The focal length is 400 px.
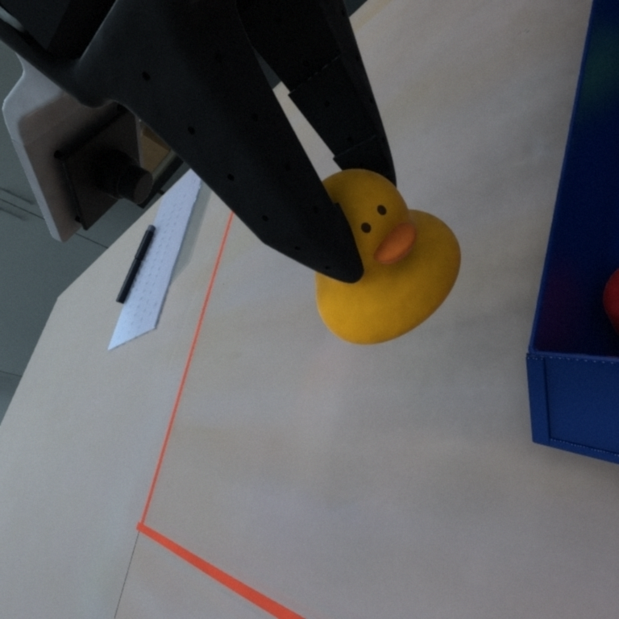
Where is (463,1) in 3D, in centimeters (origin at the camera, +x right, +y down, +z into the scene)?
(10.4, -20.9, 27.1)

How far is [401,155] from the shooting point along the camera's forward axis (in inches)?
10.11

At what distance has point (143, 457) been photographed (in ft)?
1.219

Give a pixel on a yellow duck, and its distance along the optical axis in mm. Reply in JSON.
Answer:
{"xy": [409, 261], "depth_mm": 98}

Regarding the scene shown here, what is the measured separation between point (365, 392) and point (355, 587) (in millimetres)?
83

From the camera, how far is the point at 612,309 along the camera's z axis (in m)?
0.117

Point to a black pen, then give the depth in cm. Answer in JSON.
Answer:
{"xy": [147, 237], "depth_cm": 65.4}

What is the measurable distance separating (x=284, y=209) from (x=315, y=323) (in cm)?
18.3

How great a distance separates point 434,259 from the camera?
100mm

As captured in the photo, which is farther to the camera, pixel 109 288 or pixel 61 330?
pixel 61 330

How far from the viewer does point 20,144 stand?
0.103m

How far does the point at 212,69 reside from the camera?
0.062 metres

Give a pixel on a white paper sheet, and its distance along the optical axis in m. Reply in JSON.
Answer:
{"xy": [138, 318], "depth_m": 0.549}

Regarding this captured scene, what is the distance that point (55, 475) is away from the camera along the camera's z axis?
1.852 ft

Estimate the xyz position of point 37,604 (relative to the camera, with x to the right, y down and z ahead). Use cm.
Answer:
(-28.9, 31.3, 42.7)

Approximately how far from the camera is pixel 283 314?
0.945 ft

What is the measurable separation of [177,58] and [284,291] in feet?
0.790

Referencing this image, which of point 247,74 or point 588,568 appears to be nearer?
point 247,74

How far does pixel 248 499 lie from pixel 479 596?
142 mm

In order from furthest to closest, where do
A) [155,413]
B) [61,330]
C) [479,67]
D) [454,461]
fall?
1. [61,330]
2. [155,413]
3. [479,67]
4. [454,461]
